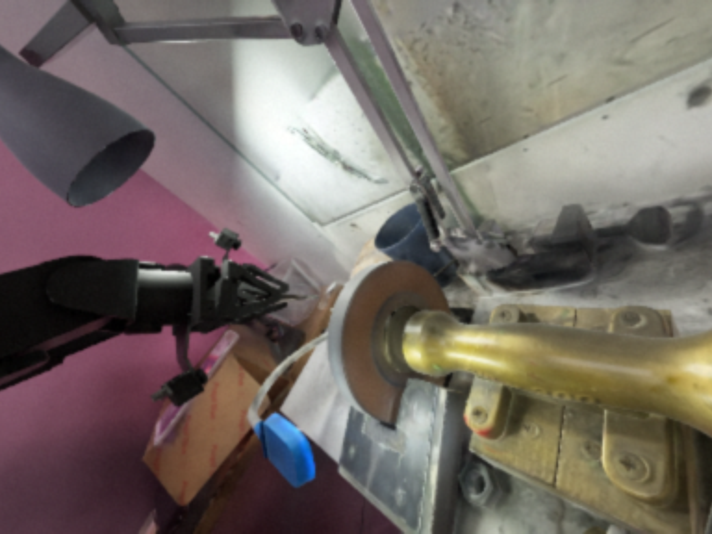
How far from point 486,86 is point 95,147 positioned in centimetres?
34.4

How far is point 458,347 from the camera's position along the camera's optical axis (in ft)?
0.649

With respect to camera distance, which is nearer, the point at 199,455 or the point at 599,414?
the point at 599,414

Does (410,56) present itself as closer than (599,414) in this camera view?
No

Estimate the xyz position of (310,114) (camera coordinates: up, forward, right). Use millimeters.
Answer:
(196, 356, -58)

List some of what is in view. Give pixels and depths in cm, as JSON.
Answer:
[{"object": "gold grinder", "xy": [599, 419], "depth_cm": 15.9}, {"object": "grey hex nut", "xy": [490, 477], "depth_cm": 19.6}, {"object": "purple nipper package", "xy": [232, 340], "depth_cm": 51.8}]

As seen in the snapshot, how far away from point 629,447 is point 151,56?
25.67 inches

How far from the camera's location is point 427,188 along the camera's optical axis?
25.4 cm

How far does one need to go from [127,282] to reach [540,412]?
1.101 ft

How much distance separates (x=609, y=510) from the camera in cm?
13.7

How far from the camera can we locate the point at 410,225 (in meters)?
0.388

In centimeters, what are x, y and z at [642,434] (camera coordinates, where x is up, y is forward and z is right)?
(-8.2, 13.6, 14.1)

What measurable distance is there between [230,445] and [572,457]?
0.476 m

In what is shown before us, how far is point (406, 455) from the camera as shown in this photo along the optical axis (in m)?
0.218

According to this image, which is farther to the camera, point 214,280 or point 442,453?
point 214,280

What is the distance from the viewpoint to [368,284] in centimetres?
24.0

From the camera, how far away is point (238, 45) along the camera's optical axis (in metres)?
0.326

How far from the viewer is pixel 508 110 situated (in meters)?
0.247
